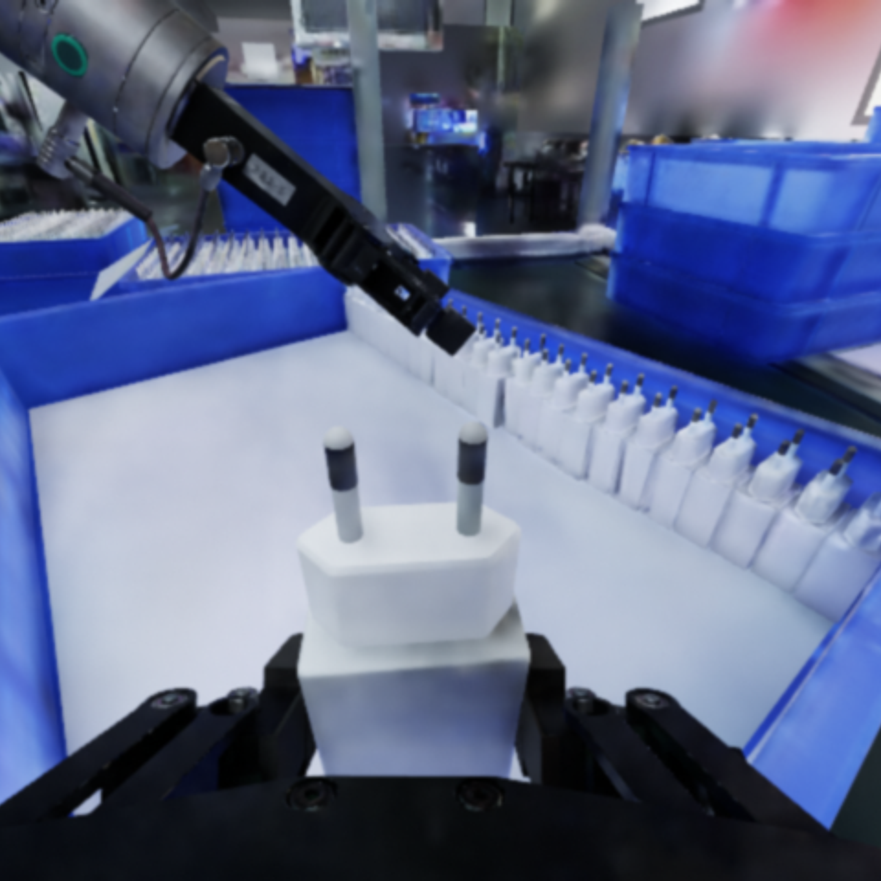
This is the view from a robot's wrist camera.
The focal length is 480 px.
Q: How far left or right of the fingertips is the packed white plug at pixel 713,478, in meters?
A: right by 0.169 meters
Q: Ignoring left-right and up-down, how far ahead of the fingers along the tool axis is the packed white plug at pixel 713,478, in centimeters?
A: ~18.9 centimeters
